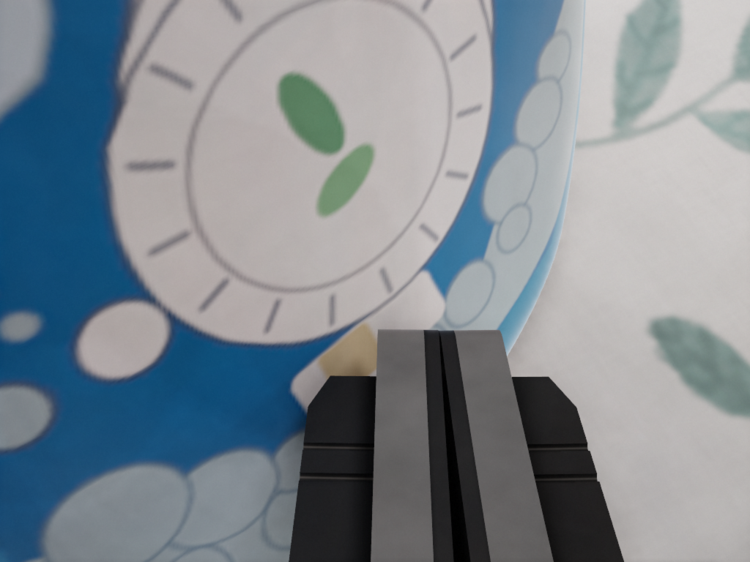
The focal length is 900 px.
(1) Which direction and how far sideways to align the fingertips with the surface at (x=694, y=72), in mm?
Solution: Probably 66 millimeters right.
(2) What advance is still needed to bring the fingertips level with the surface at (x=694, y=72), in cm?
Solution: 12 centimeters ahead.
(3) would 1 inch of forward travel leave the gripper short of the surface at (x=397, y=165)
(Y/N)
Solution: N
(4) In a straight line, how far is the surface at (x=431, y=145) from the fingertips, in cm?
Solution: About 3 centimeters from the surface at (x=431, y=145).
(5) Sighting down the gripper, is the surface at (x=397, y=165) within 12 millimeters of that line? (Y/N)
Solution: N
